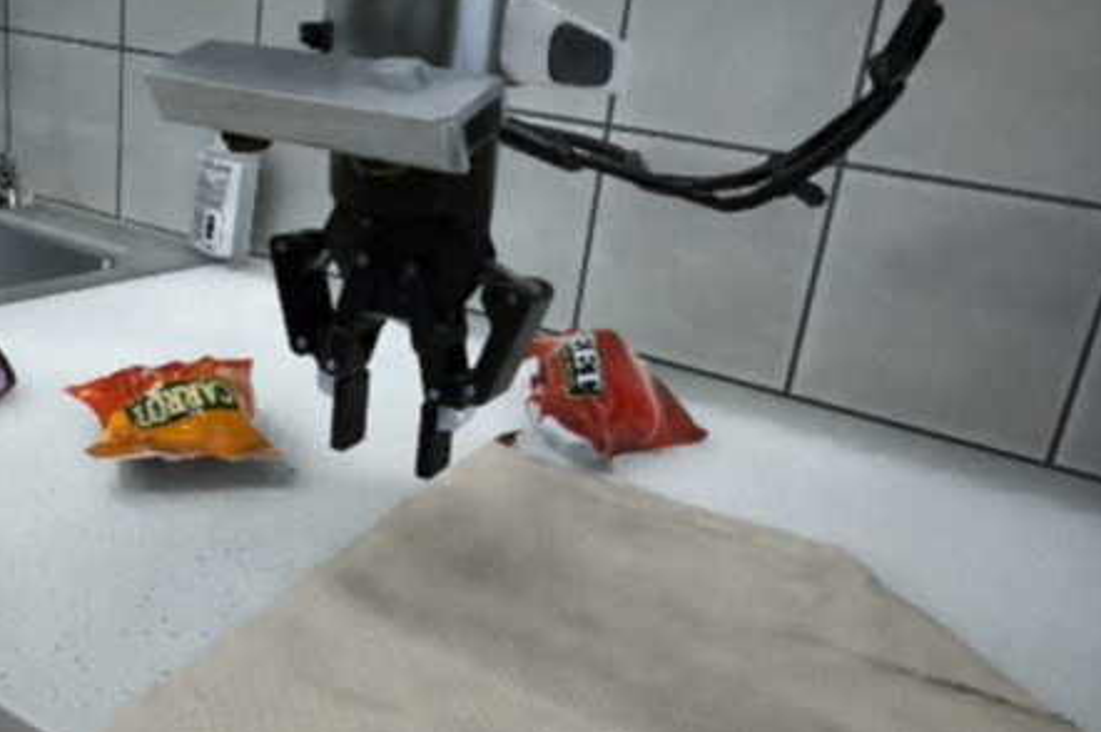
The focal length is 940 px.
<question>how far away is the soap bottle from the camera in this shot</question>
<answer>1000 millimetres</answer>
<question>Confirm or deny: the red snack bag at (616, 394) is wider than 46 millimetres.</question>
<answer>yes</answer>
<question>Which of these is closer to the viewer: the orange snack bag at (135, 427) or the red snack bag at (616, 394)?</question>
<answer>the orange snack bag</answer>
